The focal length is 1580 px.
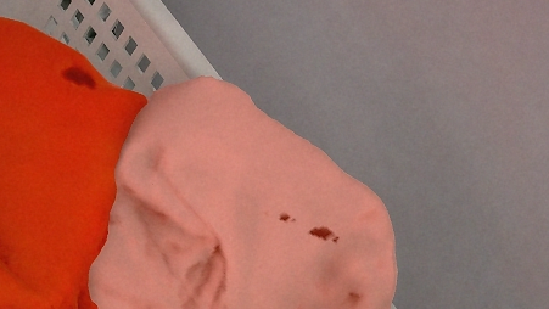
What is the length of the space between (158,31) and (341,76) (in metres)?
0.087

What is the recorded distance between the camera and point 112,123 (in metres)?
0.622

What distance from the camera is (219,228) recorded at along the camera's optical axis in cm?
60.2

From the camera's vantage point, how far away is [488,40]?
0.614 metres

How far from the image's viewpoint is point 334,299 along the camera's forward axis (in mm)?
614

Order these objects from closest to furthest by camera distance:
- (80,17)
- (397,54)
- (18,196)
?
1. (18,196)
2. (397,54)
3. (80,17)

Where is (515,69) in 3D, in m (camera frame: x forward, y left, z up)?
(0.604, -0.092, 0.032)

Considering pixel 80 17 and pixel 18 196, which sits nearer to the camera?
pixel 18 196

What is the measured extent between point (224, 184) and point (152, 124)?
3.7cm

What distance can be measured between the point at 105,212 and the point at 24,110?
0.177 ft

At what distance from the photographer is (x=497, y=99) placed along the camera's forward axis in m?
0.618

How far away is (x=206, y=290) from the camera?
60.0 cm

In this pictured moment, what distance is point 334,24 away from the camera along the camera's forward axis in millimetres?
702

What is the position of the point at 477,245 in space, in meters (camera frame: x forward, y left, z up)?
(0.651, -0.084, -0.037)

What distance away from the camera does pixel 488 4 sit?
1.996 feet

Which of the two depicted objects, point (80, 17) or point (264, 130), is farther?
point (80, 17)

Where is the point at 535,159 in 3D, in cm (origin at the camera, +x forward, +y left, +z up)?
(60.7, -10.0, -0.2)

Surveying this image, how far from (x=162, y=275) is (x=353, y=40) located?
0.502 ft

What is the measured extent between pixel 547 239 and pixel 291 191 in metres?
0.101

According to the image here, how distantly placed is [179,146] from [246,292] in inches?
2.43

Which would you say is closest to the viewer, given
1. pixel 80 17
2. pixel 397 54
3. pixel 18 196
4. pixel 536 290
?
pixel 18 196

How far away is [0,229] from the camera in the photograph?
0.573 meters

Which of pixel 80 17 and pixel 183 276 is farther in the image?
pixel 80 17
